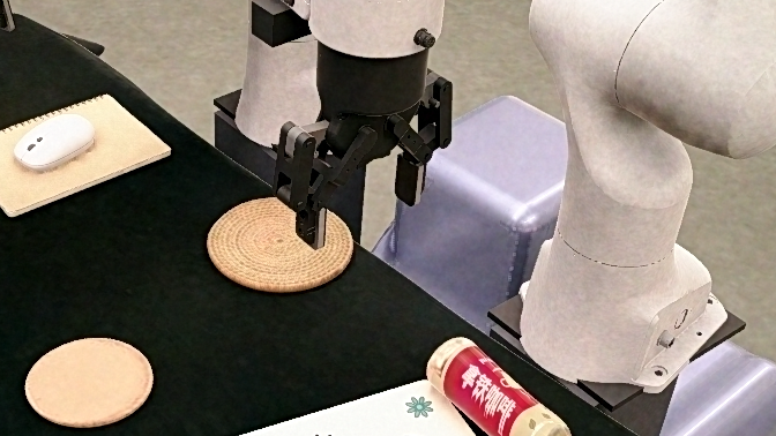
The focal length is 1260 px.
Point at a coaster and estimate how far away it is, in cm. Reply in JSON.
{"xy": [83, 390], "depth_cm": 121.8}
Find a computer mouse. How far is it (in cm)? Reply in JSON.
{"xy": [74, 138], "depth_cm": 149.4}
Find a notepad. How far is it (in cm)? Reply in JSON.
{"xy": [122, 155], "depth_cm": 151.3}
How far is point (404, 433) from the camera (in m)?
1.185
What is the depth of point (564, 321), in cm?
122.0
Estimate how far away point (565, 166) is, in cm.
146.6
